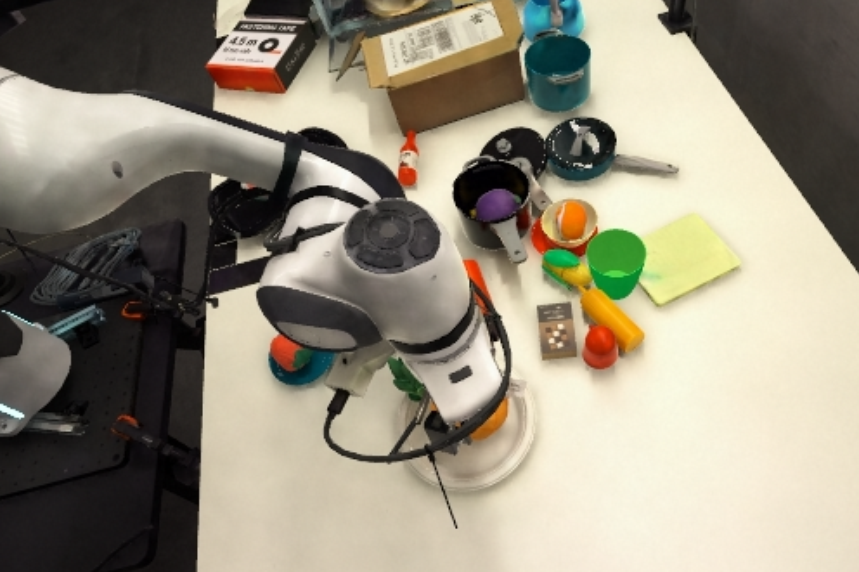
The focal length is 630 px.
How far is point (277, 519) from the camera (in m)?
0.788
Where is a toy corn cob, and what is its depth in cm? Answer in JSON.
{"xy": [553, 262], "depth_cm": 88.4}
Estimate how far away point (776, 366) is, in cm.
78.8
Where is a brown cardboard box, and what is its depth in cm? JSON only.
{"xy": [440, 85], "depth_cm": 106.2}
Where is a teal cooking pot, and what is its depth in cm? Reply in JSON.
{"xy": [570, 77], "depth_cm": 102.4}
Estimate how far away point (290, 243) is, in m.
0.512
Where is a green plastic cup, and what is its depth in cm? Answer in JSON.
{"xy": [607, 250], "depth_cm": 87.5}
